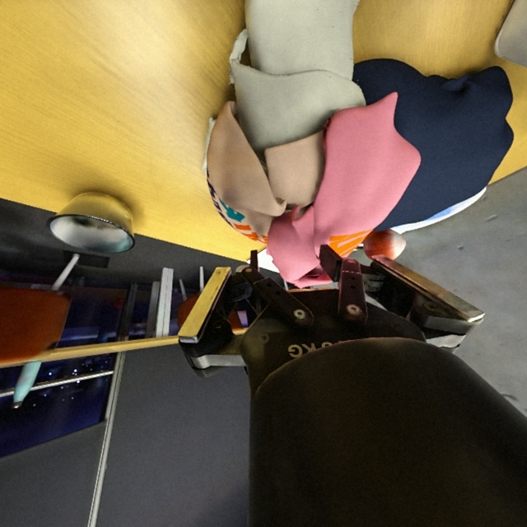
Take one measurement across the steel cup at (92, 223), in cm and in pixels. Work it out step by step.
Real size ~ 8.4 cm
Opposite edges: (86, 250), (100, 193)
Size in the image = sqrt((100 - 86)**2 + (250 - 193)**2) = 59 px
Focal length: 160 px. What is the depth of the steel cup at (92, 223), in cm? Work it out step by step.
Distance = focal length * real size / size in the image = 160 * 8.4 / 59 = 22.8 cm
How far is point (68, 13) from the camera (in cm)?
10.6
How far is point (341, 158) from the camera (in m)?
0.115
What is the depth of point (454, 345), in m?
0.078
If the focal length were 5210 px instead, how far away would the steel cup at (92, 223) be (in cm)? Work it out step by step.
Distance = focal length * real size / size in the image = 5210 * 8.4 / 59 = 741.8 cm
